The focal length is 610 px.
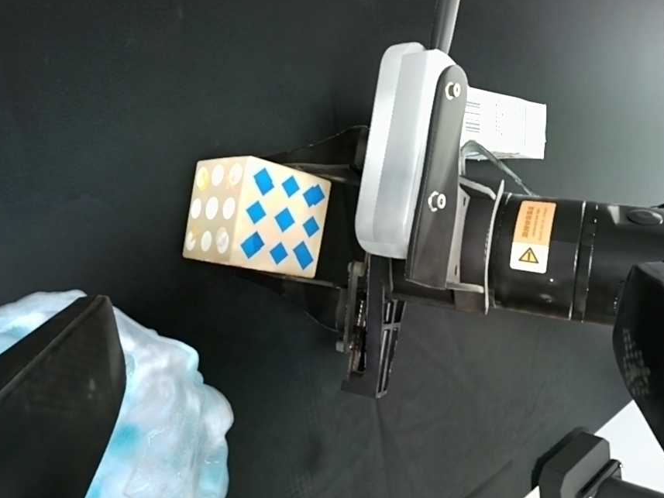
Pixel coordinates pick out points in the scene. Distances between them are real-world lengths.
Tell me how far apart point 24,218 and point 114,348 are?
0.698 feet

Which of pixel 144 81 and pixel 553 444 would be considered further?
pixel 553 444

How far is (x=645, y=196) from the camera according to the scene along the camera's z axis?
2.388 feet

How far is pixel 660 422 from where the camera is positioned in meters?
0.11

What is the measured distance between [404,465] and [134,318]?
0.26 meters

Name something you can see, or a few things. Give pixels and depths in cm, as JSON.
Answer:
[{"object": "puzzle cube", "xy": [254, 195], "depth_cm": 31.4}]

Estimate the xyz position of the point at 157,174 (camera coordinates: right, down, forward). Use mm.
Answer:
(-97, -41, 340)

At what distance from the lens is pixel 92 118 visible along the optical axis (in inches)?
12.42

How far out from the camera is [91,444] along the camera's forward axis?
4.30 inches

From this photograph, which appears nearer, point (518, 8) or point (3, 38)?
point (3, 38)

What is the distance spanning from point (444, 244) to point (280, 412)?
212mm

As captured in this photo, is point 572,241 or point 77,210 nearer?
point 572,241

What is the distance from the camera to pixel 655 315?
0.11m

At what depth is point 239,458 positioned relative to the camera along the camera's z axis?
386 mm

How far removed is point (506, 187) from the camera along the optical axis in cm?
54.7

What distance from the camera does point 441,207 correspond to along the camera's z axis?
22.9cm

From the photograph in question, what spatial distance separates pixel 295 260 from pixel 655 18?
2.046ft

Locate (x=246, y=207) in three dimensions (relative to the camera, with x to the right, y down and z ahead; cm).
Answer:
(-4.3, -2.1, 31.2)
